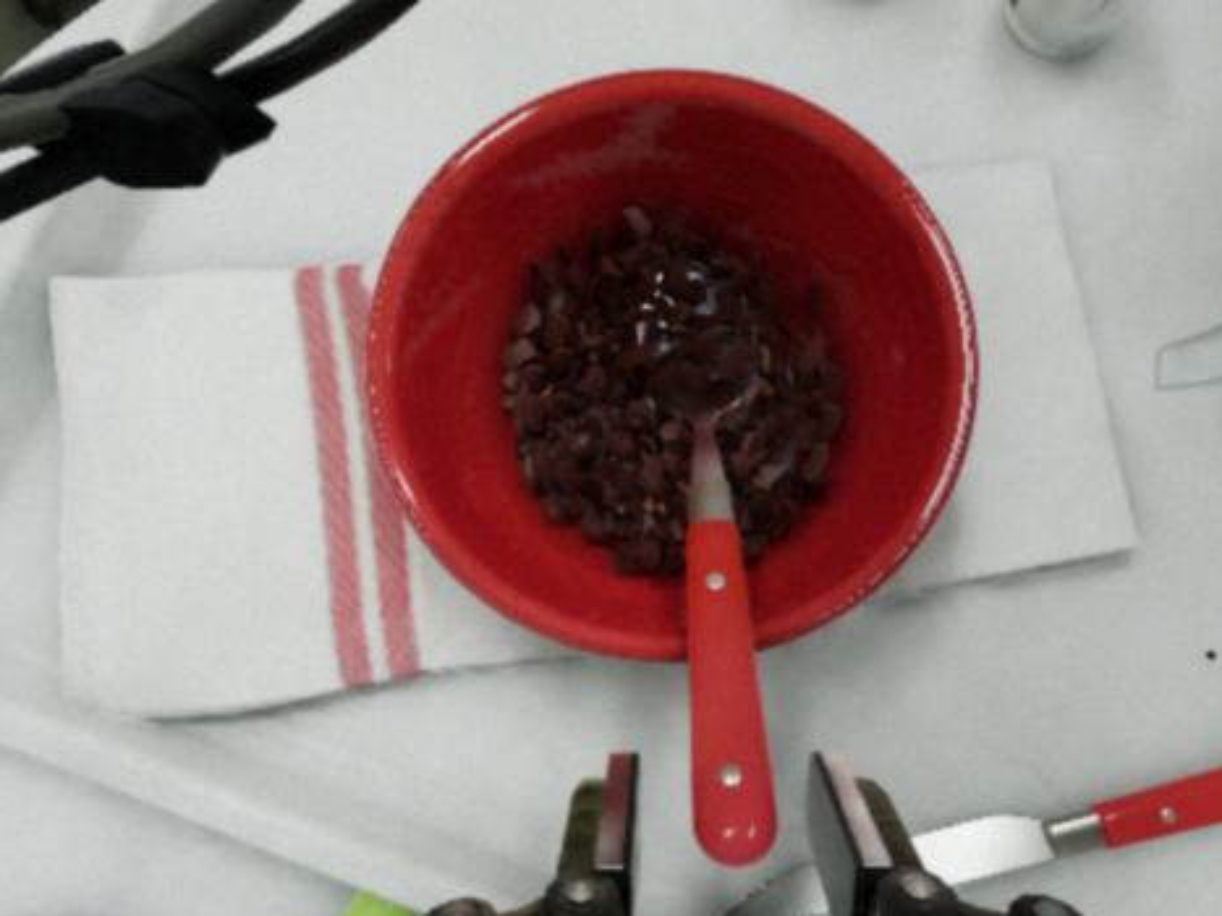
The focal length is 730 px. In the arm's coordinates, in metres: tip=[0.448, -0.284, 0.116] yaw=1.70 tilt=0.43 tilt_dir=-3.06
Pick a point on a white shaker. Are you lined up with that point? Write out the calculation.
White shaker: pixel (1047, 6)
Where the gripper would land: (698, 741)
Offset right in the image ≈ 0.122 m
Offset up in the image ≈ 0.256 m
Image right, in the arm's axes = (cos(yaw), sin(yaw)) = (cos(1.70), sin(1.70)) = (-0.129, 0.992)
Image up, in the arm's axes = (-sin(yaw), cos(yaw)) = (-0.992, -0.129)
Move = offset right · image right + offset up · image up = 0.122 · (-0.129, 0.992) + 0.256 · (-0.992, -0.129) = (-0.270, 0.088) m
Target = tip + move = (0.448, -0.284) + (-0.270, 0.088) = (0.178, -0.196) m
Distance to move = √((-0.270)² + 0.088²) = 0.284 m
Lined up (within 0.02 m)? 0.284 ≥ 0.02, so no
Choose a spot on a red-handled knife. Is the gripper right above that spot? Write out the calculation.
Red-handled knife: pixel (1123, 825)
Where the gripper would land: (698, 741)
Offset right in the image ≈ 0.134 m
Offset up in the image ≈ -0.024 m
Image right, in the arm's axes = (cos(yaw), sin(yaw)) = (cos(1.70), sin(1.70)) = (-0.129, 0.992)
Image up, in the arm's axes = (-sin(yaw), cos(yaw)) = (-0.992, -0.129)
Move = offset right · image right + offset up · image up = 0.134 · (-0.129, 0.992) + (-0.024) · (-0.992, -0.129) = (0.007, 0.136) m
Target = tip + move = (0.448, -0.284) + (0.007, 0.136) = (0.455, -0.148) m
Distance to move = √(0.007² + 0.136²) = 0.136 m
Lined up (within 0.02 m)? 0.136 ≥ 0.02, so no
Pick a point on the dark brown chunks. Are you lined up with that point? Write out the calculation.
Dark brown chunks: pixel (788, 425)
Where the gripper would land: (698, 741)
Offset right in the image ≈ 0.027 m
Offset up in the image ≈ 0.101 m
Image right, in the arm's axes = (cos(yaw), sin(yaw)) = (cos(1.70), sin(1.70)) = (-0.129, 0.992)
Image up, in the arm's axes = (-sin(yaw), cos(yaw)) = (-0.992, -0.129)
Move = offset right · image right + offset up · image up = 0.027 · (-0.129, 0.992) + 0.101 · (-0.992, -0.129) = (-0.104, 0.014) m
Target = tip + move = (0.448, -0.284) + (-0.104, 0.014) = (0.344, -0.270) m
Distance to move = √((-0.104)² + 0.014²) = 0.105 m
Lined up (within 0.02 m)? 0.105 ≥ 0.02, so no
